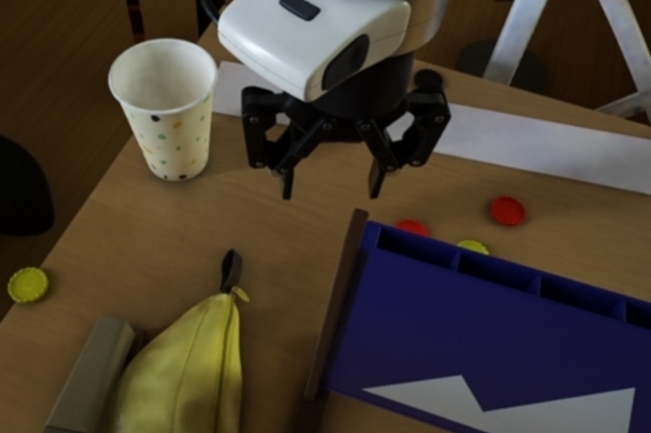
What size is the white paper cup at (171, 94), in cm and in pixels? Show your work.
Real size ≈ 12.5 cm
Edge pixels: (145, 41), (206, 162)
Size in the image = √((206 − 145)² + (162 − 41)²) = 136 px
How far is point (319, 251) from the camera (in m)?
0.541
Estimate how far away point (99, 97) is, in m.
1.651
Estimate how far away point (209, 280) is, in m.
0.522
